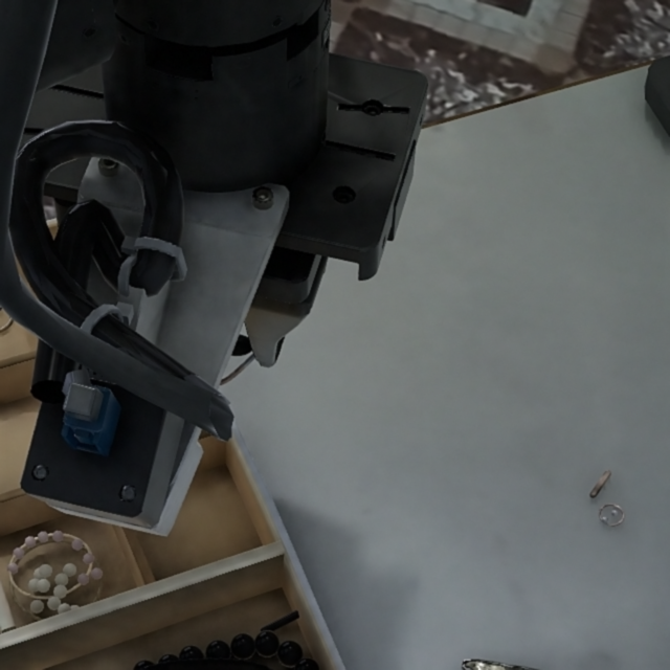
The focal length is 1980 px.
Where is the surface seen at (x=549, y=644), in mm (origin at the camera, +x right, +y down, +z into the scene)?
(65, 94, 601)

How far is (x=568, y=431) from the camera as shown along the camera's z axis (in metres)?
0.647

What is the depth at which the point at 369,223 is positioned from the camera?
0.496 m

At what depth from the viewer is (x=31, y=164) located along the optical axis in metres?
0.480

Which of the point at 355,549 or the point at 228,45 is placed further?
the point at 355,549

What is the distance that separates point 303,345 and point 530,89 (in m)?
1.131

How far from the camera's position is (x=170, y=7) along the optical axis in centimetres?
44.5

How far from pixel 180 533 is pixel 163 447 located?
0.156 meters

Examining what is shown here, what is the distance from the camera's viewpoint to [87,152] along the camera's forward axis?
0.482 meters

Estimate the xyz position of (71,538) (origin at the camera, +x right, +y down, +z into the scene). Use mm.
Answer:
(-82, 63, 614)

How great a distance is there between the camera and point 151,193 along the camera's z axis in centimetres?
46.8

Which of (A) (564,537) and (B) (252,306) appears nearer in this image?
(B) (252,306)

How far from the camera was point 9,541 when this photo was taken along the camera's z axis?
613 millimetres

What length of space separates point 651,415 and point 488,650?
0.104m

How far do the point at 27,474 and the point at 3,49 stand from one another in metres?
0.153

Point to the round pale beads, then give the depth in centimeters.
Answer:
(56, 601), 59.0 centimeters

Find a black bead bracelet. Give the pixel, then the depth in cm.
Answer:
(241, 650), 58.5 cm

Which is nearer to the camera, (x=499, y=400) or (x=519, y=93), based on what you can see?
(x=499, y=400)

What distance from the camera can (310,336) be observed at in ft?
2.191
